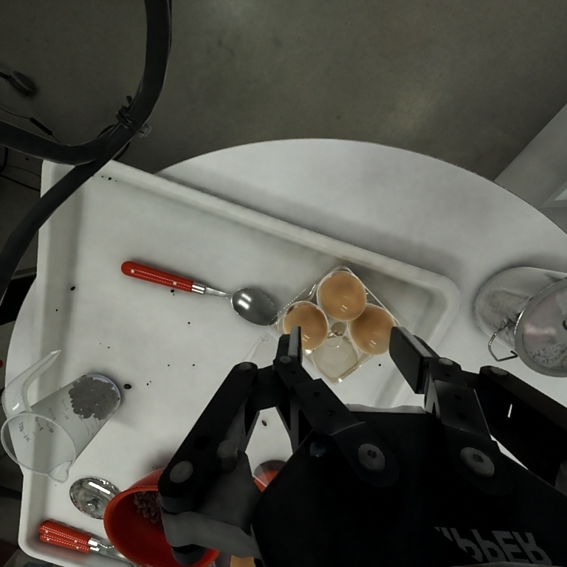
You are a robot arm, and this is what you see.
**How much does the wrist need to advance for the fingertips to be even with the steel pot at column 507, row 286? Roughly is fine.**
10 centimetres

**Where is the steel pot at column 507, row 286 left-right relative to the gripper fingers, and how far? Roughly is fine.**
18 centimetres to the right

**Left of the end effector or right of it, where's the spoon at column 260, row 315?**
left

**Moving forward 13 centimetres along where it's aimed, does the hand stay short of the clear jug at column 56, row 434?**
no

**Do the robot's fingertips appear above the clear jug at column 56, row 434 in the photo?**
yes

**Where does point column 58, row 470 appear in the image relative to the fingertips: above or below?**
below

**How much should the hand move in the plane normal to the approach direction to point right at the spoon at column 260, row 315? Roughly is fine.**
7 centimetres to the left, then 3 centimetres down

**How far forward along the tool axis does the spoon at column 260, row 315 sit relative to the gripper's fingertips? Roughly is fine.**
11 centimetres

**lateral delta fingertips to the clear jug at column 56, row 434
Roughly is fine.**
33 centimetres to the left

